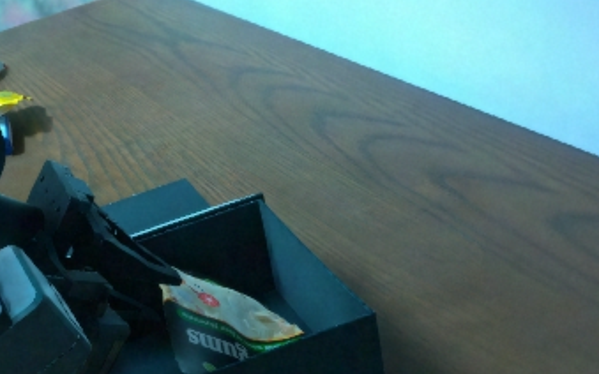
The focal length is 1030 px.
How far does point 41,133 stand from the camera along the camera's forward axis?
1.159 metres

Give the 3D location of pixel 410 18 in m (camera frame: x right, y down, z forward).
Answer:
(0.124, -0.189, 1.181)

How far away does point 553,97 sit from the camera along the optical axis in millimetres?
1013

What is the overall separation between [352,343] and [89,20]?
42.49 inches

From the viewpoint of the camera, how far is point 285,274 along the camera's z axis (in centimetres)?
73.0

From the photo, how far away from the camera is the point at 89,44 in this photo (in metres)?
1.436

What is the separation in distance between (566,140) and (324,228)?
0.300m

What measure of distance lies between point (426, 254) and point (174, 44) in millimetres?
678

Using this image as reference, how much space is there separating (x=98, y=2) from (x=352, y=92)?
0.678 meters

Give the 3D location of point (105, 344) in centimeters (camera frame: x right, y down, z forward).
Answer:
(-9.9, 8.1, 52.0)

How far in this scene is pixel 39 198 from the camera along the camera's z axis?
59.1 centimetres

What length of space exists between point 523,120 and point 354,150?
200 mm

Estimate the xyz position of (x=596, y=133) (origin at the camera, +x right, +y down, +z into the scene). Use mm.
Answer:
(271, -49, 979)

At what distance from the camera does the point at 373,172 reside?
92.8cm

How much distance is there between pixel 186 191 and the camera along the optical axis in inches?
37.45

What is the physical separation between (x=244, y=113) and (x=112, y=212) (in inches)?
8.88

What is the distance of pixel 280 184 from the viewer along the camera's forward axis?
937mm

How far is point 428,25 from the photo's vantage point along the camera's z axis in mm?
1156
